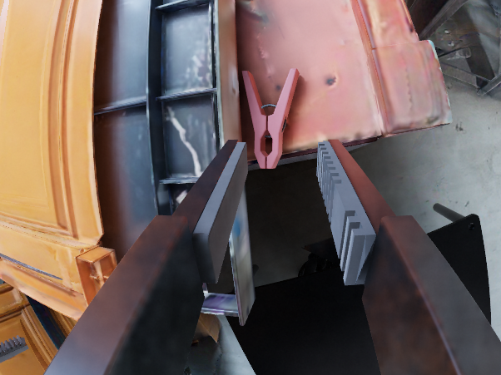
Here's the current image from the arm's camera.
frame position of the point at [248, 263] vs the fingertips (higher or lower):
lower
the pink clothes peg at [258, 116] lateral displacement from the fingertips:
left: 0.013 metres
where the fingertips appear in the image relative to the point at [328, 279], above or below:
above
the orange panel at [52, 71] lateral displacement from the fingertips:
left: 0.160 metres
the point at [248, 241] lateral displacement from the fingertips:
left: 0.018 metres
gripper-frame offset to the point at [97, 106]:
left: 0.126 metres / up: 0.010 metres / forward: 0.070 metres
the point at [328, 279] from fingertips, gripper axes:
right: 0.083 metres / down: 0.309 metres / forward: 0.245 metres
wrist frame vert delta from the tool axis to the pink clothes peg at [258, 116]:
up: 0.004 metres
